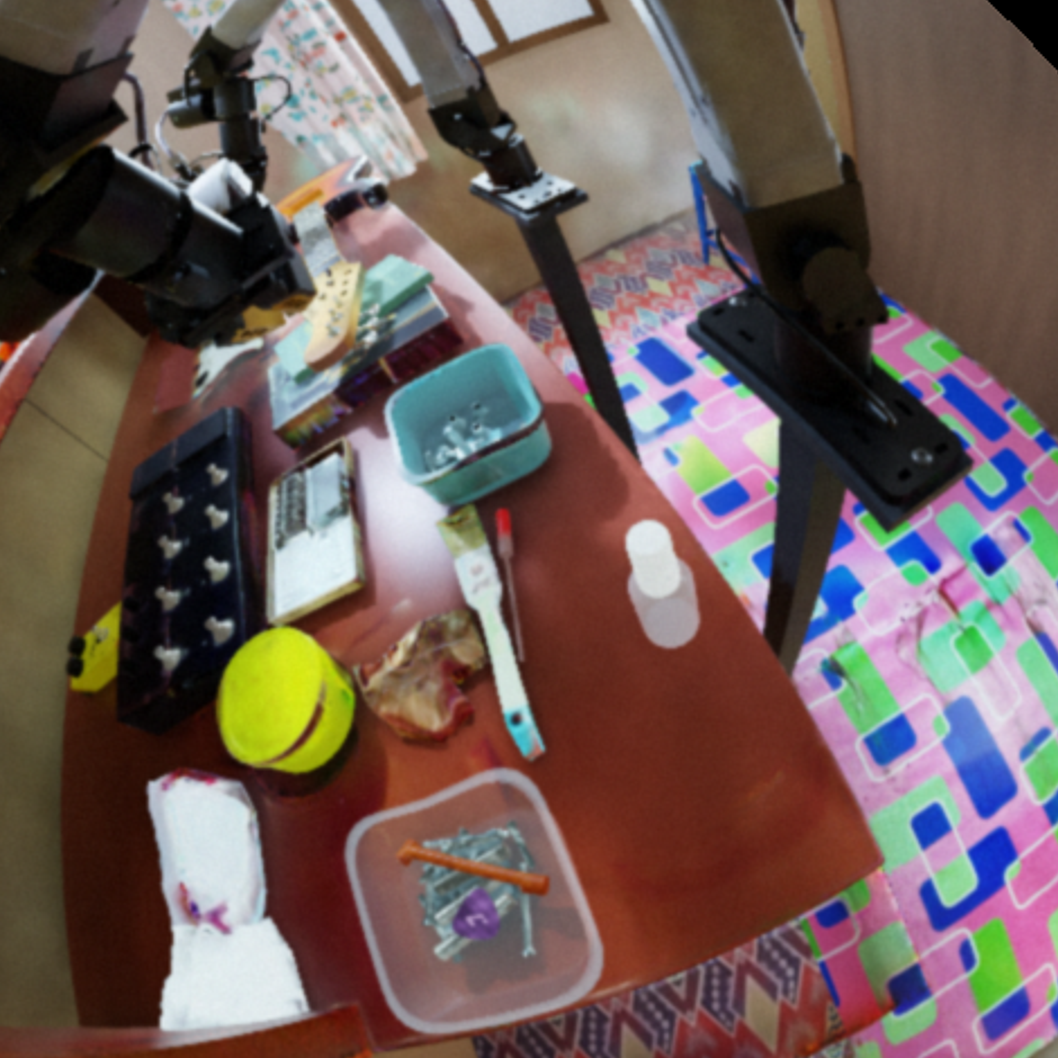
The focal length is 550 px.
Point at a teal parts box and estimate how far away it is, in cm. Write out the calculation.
Pixel: (503, 464)
Edges: (396, 463), (537, 392)
Span in pixels = sqrt((537 - 396)^2 + (463 - 392)^2) = 158 px
Actual span ≈ 10.5 cm
Depth = focal length * actual span / span in pixels = 550 * 10.5 / 158 = 36.6 cm
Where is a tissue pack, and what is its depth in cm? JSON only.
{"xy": [194, 836], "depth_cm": 31.4}
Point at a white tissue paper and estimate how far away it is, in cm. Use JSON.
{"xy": [205, 996], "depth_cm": 24.3}
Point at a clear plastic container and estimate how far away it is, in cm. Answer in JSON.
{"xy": [397, 935], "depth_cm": 24.8}
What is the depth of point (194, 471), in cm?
52.8
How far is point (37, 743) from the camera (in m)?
0.496
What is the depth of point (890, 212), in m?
0.916
